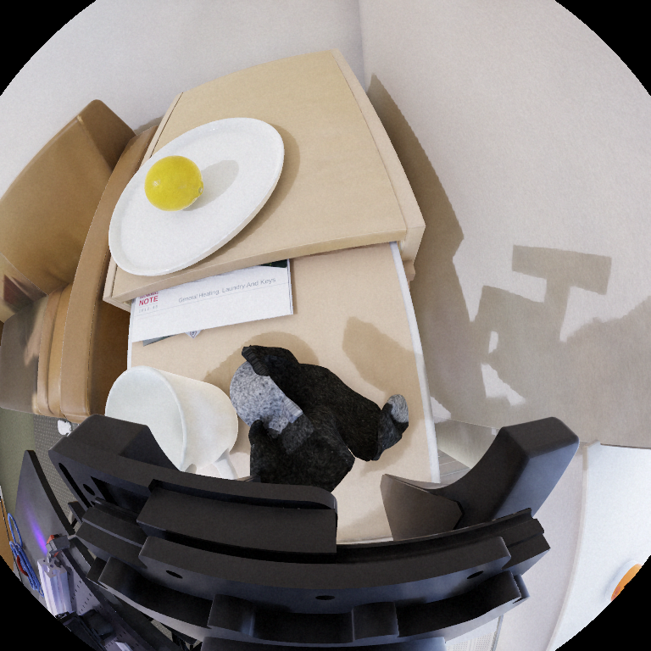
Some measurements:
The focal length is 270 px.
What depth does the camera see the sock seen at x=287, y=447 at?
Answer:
approx. 14.3 cm
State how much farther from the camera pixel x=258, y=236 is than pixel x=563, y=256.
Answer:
approx. 9.9 cm
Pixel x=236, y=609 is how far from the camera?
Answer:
approx. 2.1 cm
